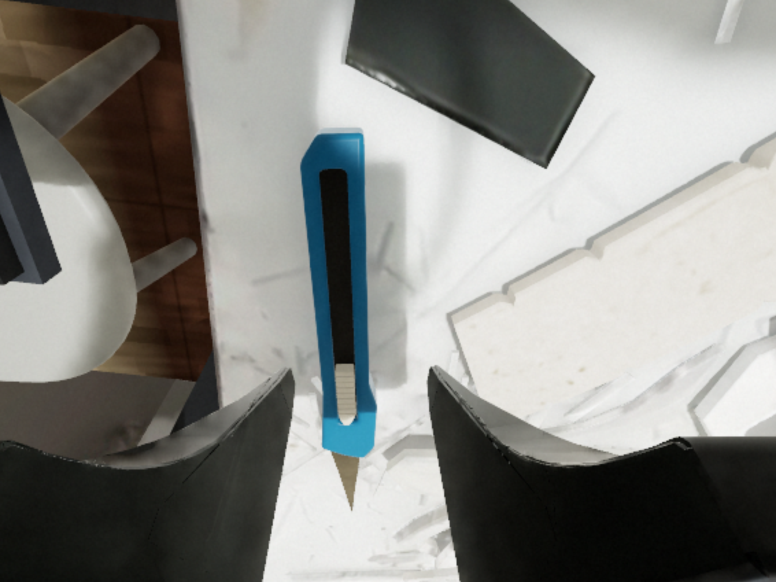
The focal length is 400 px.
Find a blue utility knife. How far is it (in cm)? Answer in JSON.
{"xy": [343, 387], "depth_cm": 17.2}
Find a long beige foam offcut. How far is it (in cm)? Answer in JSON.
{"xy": [529, 331], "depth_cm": 16.3}
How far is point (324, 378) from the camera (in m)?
0.17
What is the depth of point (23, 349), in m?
0.36
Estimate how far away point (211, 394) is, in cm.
54.8
